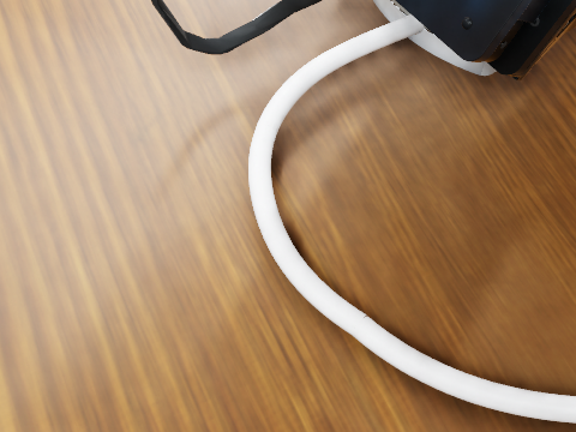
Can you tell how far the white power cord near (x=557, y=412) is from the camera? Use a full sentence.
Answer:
The depth of the white power cord near (x=557, y=412) is 256 millimeters.
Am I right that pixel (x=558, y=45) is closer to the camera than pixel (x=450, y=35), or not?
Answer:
no
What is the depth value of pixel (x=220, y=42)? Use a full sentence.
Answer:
Looking through the camera, pixel (x=220, y=42) is about 321 millimeters away.
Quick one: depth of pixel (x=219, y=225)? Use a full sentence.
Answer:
In this image, the depth of pixel (x=219, y=225) is roughly 299 millimeters.
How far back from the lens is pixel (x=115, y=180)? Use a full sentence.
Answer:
The camera is separated from pixel (x=115, y=180) by 307 millimeters.
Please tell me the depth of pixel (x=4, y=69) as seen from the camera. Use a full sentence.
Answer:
The range from the camera to pixel (x=4, y=69) is 335 millimeters.
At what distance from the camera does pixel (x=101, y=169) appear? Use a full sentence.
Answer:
The z-distance from the camera to pixel (x=101, y=169) is 310 millimeters.
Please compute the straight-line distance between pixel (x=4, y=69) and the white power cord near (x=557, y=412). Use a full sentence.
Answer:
A string stretched from pixel (x=4, y=69) to the white power cord near (x=557, y=412) would measure 238 millimeters.
